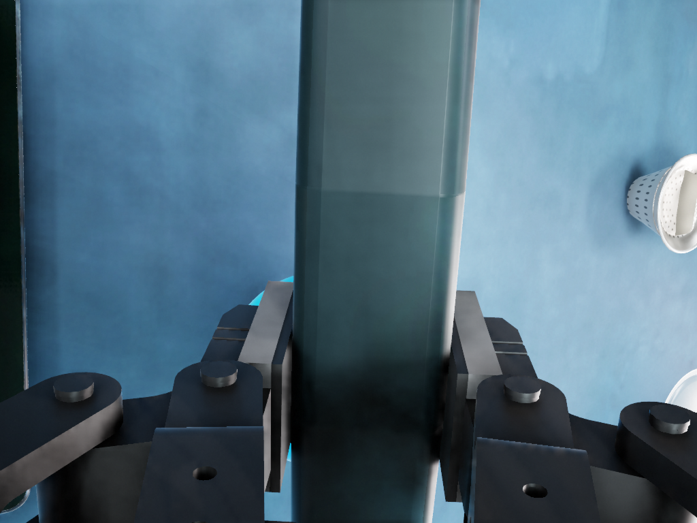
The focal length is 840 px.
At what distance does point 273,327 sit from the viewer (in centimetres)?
13.4

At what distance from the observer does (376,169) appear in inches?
4.66

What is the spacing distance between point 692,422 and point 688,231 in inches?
11.90

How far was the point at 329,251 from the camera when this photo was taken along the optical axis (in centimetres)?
12.2

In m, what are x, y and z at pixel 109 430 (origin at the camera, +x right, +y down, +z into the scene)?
(-0.031, 0.022, 0.108)

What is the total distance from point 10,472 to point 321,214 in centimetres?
5.3

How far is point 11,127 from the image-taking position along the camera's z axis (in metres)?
0.230

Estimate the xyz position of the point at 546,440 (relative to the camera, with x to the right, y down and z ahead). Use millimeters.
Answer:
(24, 22, 103)

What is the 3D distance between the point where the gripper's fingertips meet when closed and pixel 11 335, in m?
0.132

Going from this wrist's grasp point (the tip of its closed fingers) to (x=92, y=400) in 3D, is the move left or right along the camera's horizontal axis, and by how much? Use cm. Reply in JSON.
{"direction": "left", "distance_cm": 3.7}

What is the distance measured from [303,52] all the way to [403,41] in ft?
0.046

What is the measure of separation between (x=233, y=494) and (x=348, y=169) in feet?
0.172

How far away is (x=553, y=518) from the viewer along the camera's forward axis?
8.0 centimetres

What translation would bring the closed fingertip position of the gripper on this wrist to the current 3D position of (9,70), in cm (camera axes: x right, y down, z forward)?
(-9.6, -6.8, 7.3)

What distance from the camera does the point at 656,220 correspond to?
1.257 feet

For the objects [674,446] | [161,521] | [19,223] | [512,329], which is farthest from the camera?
[19,223]

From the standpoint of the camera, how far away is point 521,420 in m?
0.108

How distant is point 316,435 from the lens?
134 millimetres

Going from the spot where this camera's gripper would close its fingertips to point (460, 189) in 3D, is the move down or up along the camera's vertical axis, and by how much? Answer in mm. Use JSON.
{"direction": "up", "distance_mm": 26}

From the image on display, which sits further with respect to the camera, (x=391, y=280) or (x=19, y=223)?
(x=19, y=223)

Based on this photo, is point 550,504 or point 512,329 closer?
point 550,504

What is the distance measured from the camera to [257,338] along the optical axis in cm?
13.0

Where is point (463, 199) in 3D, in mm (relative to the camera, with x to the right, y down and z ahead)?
(17, -9, 122)

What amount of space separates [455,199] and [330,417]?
0.132ft

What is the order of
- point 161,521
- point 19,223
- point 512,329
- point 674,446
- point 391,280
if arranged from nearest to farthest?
point 161,521 → point 674,446 → point 391,280 → point 512,329 → point 19,223

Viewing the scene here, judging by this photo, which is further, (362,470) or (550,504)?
(362,470)
